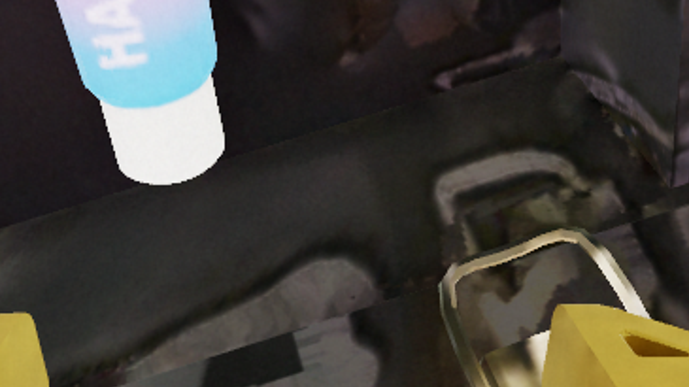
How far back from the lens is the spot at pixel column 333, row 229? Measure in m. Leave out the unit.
0.208

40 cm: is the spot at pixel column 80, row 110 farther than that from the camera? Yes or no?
No

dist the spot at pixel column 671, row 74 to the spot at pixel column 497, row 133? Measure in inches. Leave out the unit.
2.0

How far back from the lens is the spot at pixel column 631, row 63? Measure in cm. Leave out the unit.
19.3

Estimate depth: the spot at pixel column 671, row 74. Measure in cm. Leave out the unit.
17.7

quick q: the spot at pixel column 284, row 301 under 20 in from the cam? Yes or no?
Yes

